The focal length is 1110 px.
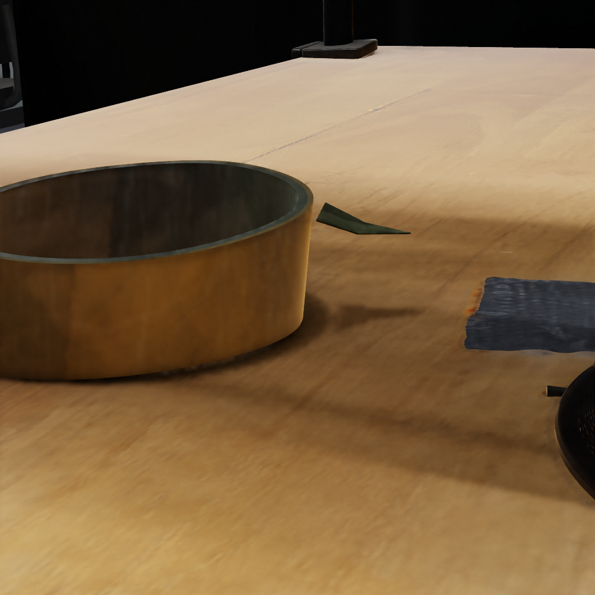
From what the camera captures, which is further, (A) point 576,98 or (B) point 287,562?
(A) point 576,98

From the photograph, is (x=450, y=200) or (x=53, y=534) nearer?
(x=53, y=534)

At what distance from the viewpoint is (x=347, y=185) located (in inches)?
14.97

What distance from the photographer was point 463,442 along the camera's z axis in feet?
0.61

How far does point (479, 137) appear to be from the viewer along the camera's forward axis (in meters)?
0.46

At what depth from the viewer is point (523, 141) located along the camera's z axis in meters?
0.45

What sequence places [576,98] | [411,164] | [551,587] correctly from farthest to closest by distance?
[576,98], [411,164], [551,587]

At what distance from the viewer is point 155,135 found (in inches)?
19.27

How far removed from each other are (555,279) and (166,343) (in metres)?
0.10

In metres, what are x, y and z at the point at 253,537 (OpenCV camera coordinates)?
(-0.006, 0.035, 0.160)

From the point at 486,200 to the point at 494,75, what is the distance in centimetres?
31.7

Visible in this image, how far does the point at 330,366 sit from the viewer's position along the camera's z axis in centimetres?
22.2

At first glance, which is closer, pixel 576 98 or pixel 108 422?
pixel 108 422

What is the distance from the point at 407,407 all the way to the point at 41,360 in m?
0.07

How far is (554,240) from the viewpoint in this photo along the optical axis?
1.001 ft

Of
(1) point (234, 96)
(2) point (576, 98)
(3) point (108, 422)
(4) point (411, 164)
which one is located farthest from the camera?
(1) point (234, 96)

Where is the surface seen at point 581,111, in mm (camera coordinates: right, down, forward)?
(132, -87, 516)

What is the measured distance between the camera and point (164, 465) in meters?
0.18

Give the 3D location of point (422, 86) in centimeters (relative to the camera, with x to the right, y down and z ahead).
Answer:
(7.0, -11.7, 61.6)

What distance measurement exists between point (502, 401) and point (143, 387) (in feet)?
0.23

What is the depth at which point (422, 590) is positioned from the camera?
14.6 centimetres

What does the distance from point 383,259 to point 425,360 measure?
74 mm

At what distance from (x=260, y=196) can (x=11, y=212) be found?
61 mm
